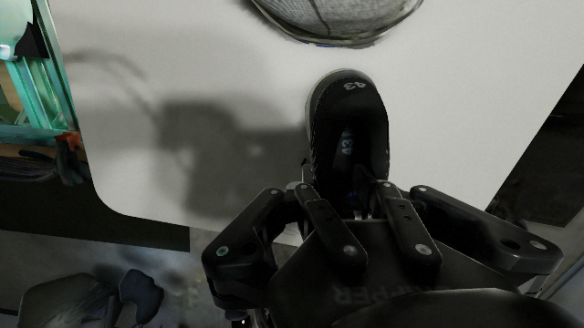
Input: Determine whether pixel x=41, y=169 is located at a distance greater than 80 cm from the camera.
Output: No
